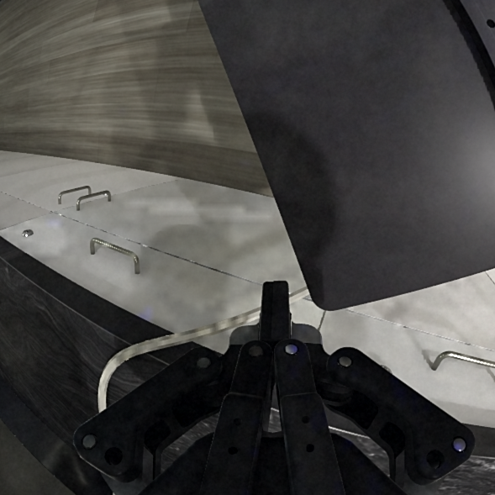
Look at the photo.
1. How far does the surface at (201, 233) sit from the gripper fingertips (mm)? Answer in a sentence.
The distance separating the surface at (201, 233) from the fingertips is 450 mm.
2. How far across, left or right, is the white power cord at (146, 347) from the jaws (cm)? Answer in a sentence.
Compared with the fingertips, the white power cord at (146, 347) sits off to the side by 11.5 cm to the left.
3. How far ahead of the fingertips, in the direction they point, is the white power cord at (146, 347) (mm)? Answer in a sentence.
Moving straight along its axis, the tool tip reaches the level of the white power cord at (146, 347) after 43 mm.
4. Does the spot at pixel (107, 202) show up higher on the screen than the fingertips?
Yep.
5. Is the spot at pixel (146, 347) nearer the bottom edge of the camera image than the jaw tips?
Yep.
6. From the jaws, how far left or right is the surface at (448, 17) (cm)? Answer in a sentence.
For the fingers to line up with the surface at (448, 17), the hand should shift 10.7 cm to the right.
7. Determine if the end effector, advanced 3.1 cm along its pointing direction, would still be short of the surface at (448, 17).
yep
